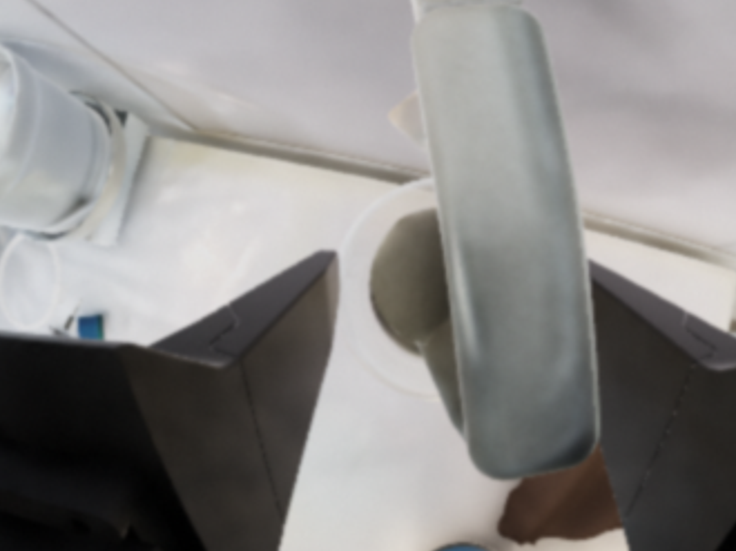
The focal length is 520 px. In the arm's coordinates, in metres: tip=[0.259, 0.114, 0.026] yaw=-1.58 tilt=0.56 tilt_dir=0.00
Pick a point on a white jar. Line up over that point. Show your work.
White jar: pixel (34, 170)
Going straight down, the gripper lands at: (450, 277)
Offset right in the image ≈ -0.174 m
Offset up in the image ≈ 0.045 m
Image right, in the arm's axes = (cos(yaw), sin(yaw)) = (cos(-1.58), sin(-1.58)) = (-0.009, -1.000)
Image up, in the arm's axes = (-sin(yaw), cos(yaw)) = (1.000, -0.009)
Move = offset right × image right + offset up × image up = -0.174 × (-0.009, -1.000) + 0.045 × (1.000, -0.009) = (0.047, 0.174) m
New position = tip + move = (0.259, 0.114) + (0.047, 0.174) = (0.306, 0.288) m
Length of the move = √(0.047² + 0.174²) = 0.180 m
Already lined up (within 0.02 m)? 0.180 ≥ 0.02, so no
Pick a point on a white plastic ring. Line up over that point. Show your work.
White plastic ring: pixel (56, 295)
Going straight down, the gripper lands at: (450, 277)
Offset right in the image ≈ -0.222 m
Offset up in the image ≈ -0.008 m
Image right, in the arm's axes = (cos(yaw), sin(yaw)) = (cos(-1.58), sin(-1.58)) = (-0.009, -1.000)
Image up, in the arm's axes = (-sin(yaw), cos(yaw)) = (1.000, -0.009)
Move = offset right × image right + offset up × image up = -0.222 × (-0.009, -1.000) + (-0.008) × (1.000, -0.009) = (-0.006, 0.222) m
New position = tip + move = (0.259, 0.114) + (-0.006, 0.222) = (0.253, 0.336) m
Length of the move = √((-0.006)² + 0.222²) = 0.222 m
Already lined up (within 0.02 m)? 0.222 ≥ 0.02, so no
